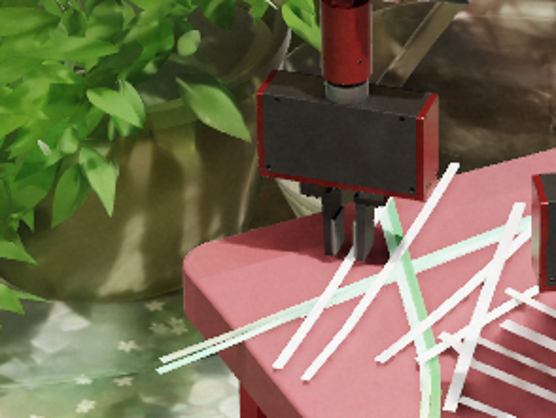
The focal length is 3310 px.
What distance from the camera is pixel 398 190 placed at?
2.825 m

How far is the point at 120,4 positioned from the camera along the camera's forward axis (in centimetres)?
345.2

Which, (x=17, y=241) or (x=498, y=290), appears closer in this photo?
(x=498, y=290)

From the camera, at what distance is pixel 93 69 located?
348.5 centimetres

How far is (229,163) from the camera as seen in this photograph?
3.698 m

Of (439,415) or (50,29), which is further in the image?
(50,29)

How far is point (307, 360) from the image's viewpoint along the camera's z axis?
9.094 ft

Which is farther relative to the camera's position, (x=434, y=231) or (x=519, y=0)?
(x=519, y=0)

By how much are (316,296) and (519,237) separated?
19.5cm

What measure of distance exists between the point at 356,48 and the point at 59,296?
1079 mm

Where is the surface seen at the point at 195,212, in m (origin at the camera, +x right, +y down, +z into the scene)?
(-0.092, 0.004, 3.707)

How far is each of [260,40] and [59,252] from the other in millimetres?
338

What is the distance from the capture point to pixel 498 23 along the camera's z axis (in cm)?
401.3

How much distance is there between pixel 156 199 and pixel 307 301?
83.3cm

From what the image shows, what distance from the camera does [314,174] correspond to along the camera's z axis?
112.06 inches

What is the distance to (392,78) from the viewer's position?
3797 mm

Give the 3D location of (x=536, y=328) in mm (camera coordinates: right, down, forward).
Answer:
(218, 101, 2801)
